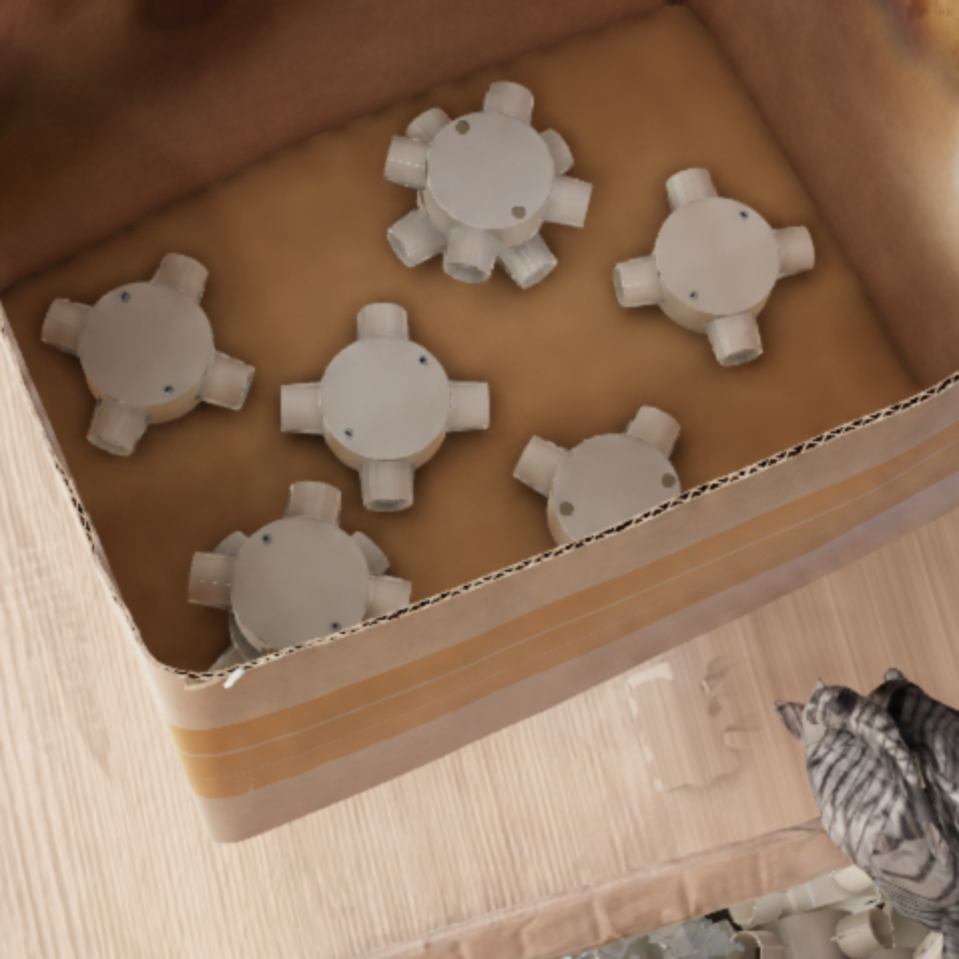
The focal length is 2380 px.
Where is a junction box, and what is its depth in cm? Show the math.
Pixel: (707, 277)
Edge pixels: (679, 324), (748, 206)
Apparent size = sqrt((748 - 679)^2 + (324 - 206)^2) = 137 px
Physical size: about 6.8 cm
Distance = focal length * physical size / apparent size = 2380 * 6.8 / 137 = 118.1 cm
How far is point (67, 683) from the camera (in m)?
1.299
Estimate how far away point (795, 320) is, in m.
1.205
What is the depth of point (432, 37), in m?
1.171
